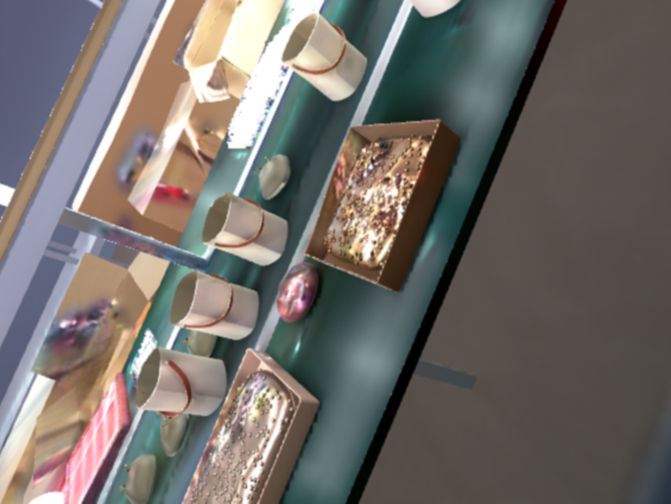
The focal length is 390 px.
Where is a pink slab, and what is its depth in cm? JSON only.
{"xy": [101, 426], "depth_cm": 120.4}
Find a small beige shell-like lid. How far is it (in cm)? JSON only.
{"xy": [274, 180], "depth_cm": 92.1}
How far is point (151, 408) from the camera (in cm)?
74.3
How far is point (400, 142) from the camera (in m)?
0.611
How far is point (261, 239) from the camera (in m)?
0.791
